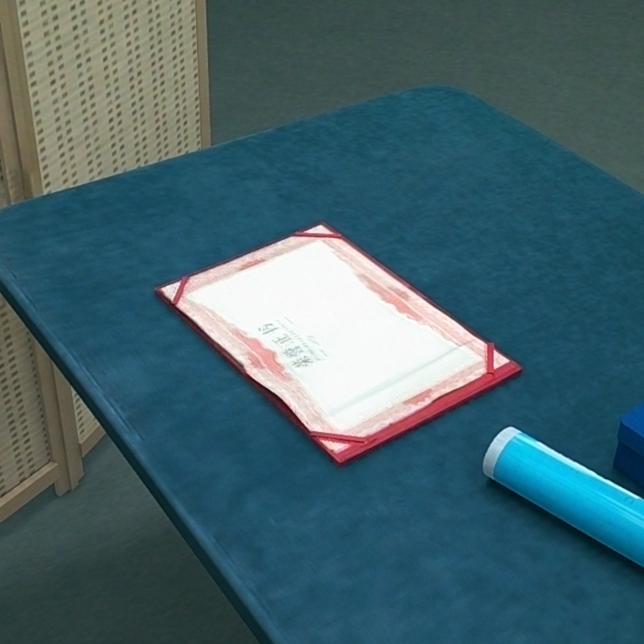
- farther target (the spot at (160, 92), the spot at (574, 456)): The spot at (160, 92)
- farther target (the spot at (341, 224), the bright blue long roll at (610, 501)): The spot at (341, 224)
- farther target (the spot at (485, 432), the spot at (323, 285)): The spot at (323, 285)
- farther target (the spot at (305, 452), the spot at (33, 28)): The spot at (33, 28)
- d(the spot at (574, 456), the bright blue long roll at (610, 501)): 10.7 cm
